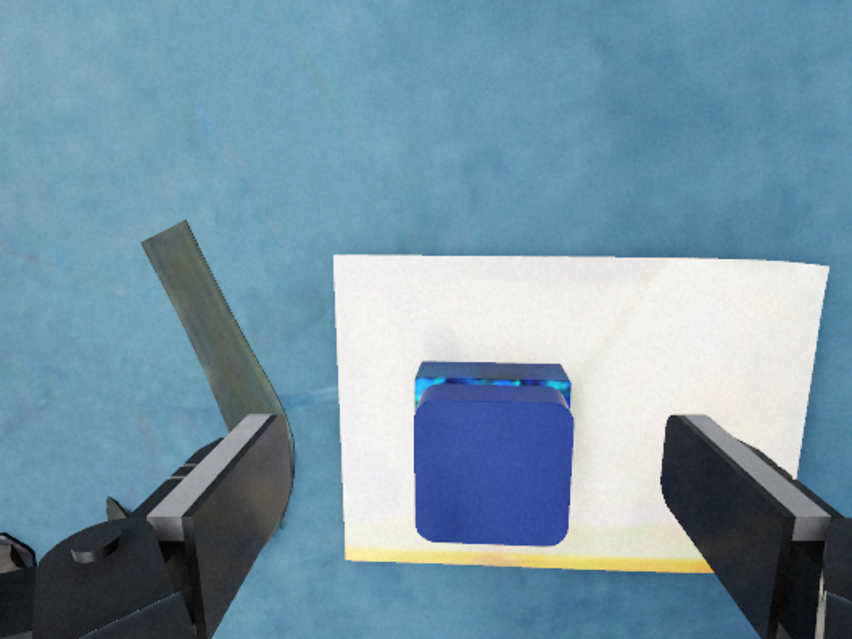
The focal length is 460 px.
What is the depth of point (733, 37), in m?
0.183
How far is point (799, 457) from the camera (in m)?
0.214
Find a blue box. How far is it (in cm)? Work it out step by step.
Pixel: (516, 443)
Edge pixels: (491, 545), (495, 362)
Apparent size = √((495 - 491)² + (545 - 362)²) = 183 px
Real size ≈ 7.1 cm
Depth = focal length × real size / apparent size = 460 × 7.1 / 183 = 17.8 cm
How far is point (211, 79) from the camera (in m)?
0.195
